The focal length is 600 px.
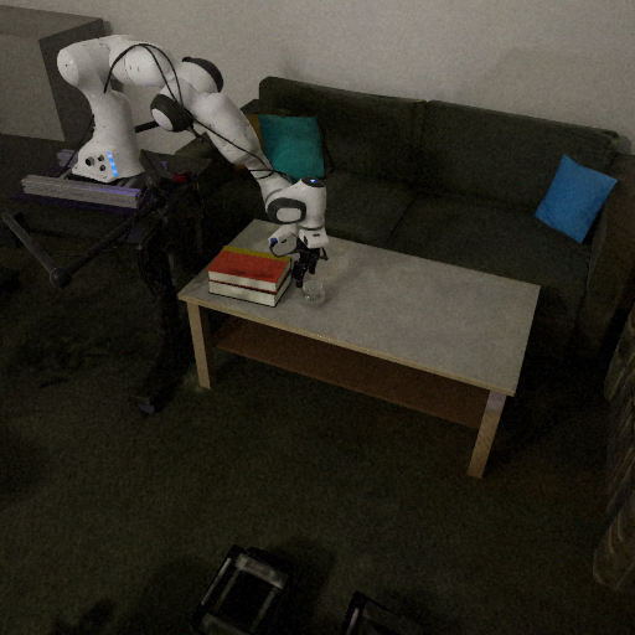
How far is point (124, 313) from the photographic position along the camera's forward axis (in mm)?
2632

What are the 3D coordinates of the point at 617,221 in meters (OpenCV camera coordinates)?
(1.044, -0.335, 2.084)

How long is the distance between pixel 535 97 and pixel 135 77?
1.739 m

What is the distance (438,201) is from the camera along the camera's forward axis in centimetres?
268.0

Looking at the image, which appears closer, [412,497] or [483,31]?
[412,497]

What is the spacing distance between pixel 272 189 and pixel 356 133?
1.081 metres

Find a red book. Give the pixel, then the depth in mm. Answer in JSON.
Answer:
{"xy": [227, 272], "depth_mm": 1955}

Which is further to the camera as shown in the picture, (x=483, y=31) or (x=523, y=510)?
(x=483, y=31)

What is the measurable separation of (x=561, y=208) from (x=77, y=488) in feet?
6.662

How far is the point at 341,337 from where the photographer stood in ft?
6.045

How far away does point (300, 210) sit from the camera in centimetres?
171.2

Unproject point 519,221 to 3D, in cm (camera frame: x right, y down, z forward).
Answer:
(84.2, -40.2, 249.8)

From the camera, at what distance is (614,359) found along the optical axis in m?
2.093

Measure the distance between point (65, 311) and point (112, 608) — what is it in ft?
4.608

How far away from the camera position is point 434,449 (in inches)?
81.46

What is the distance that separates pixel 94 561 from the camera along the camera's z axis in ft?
5.711

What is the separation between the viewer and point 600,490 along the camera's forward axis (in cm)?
194.7

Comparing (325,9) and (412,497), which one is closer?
(412,497)
